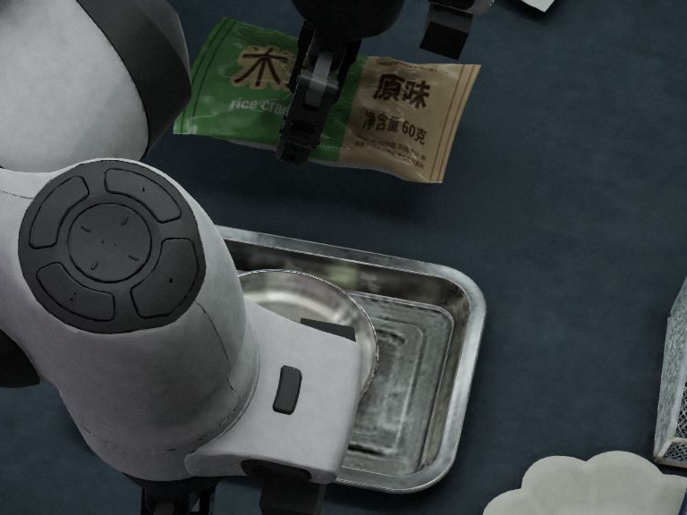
Find the distance between the surface at x=489, y=143 and the camera.
1.48 m
how far away is the white wire mesh basket at x=677, y=345 from the camera in this shot
1.33 m
Guess how far the surface at x=640, y=24 is from the lens.
1.55 m
What's the camera depth reading for the surface at x=656, y=43?
1.54 m
Distance between the white wire mesh basket at x=677, y=345 and the surface at x=452, y=76 please
0.25 m
